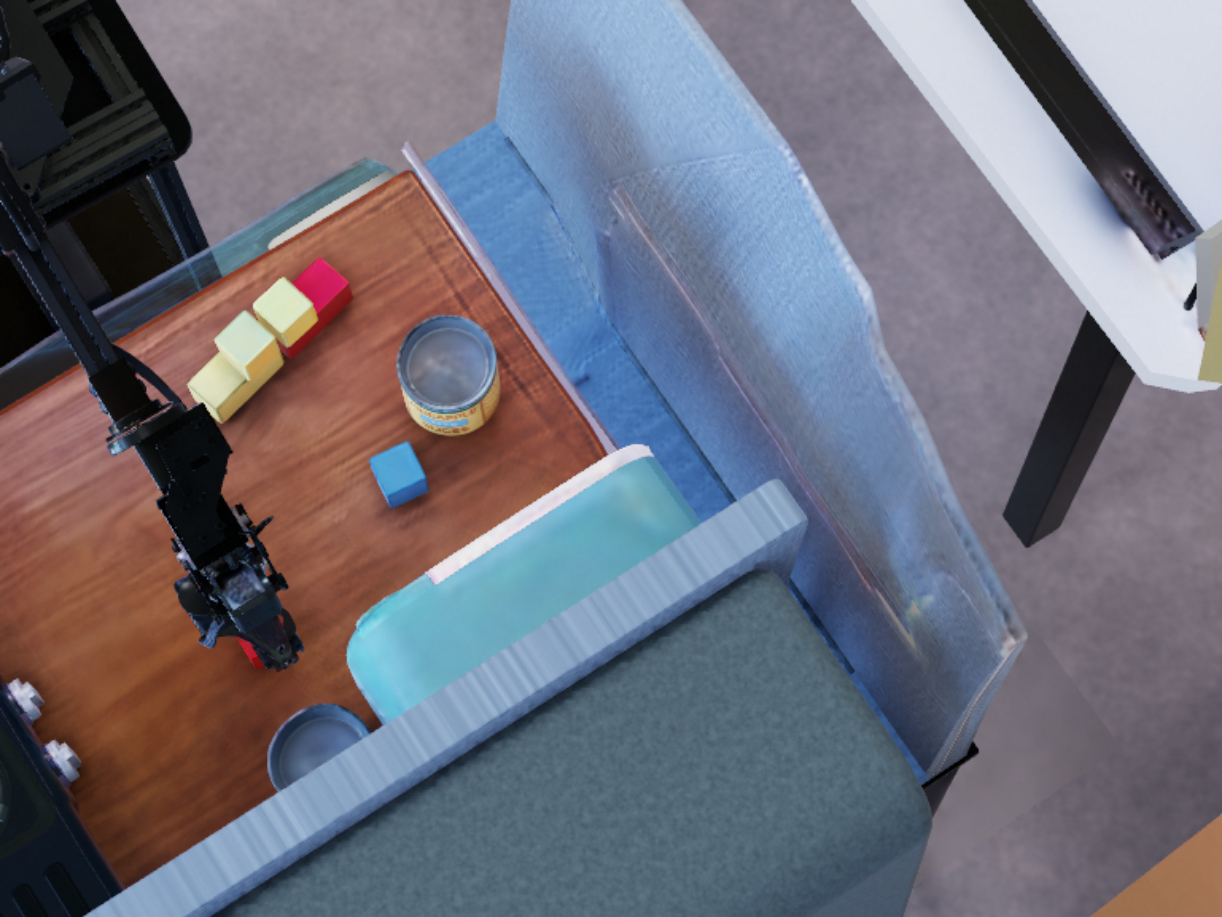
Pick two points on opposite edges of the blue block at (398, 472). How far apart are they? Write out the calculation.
True size ~ 3.7 cm
Edge pixels: (388, 449), (410, 499)
Size in pixels = sqrt((410 - 388)**2 + (499 - 449)**2) = 55 px
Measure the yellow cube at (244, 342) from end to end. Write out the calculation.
True size ~ 3.8 cm
Edge pixels: (227, 325), (267, 365)
Size in pixels = sqrt((267 - 227)**2 + (365 - 325)**2) = 57 px
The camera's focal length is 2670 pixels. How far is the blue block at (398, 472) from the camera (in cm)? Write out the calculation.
Depth = focal length * true size / size in pixels = 2670 * 3.7 / 55 = 179.6 cm
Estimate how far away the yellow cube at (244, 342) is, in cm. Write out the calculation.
Depth = focal length * true size / size in pixels = 2670 * 3.8 / 57 = 178.0 cm
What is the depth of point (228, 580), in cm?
156.1
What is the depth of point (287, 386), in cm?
180.3
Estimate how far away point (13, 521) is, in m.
1.777
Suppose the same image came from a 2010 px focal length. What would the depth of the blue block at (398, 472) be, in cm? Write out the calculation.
Depth = focal length * true size / size in pixels = 2010 * 3.7 / 55 = 135.2 cm
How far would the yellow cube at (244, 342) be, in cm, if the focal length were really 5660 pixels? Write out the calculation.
Depth = focal length * true size / size in pixels = 5660 * 3.8 / 57 = 377.3 cm
